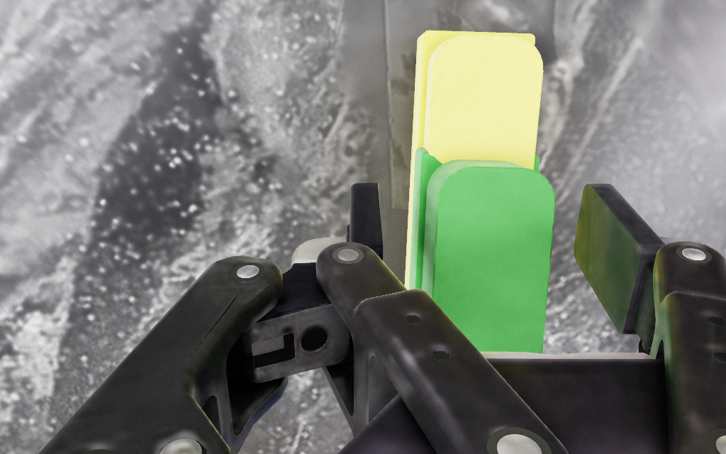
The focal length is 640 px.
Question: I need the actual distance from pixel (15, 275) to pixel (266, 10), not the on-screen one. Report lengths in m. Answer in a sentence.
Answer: Between pixel (15, 275) and pixel (266, 10), the distance is 0.138 meters.

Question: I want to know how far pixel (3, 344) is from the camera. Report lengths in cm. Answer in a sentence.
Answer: In camera coordinates, pixel (3, 344) has a depth of 25.2 centimeters.

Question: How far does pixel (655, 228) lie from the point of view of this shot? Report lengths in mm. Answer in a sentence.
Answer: In camera coordinates, pixel (655, 228) has a depth of 232 millimeters.

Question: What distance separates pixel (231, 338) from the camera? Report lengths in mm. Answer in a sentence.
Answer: The depth of pixel (231, 338) is 104 millimeters.

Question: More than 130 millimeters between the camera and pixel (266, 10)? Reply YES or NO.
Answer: YES.

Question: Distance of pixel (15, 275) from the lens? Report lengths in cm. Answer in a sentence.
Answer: From the viewpoint of this photo, pixel (15, 275) is 24.5 centimeters away.

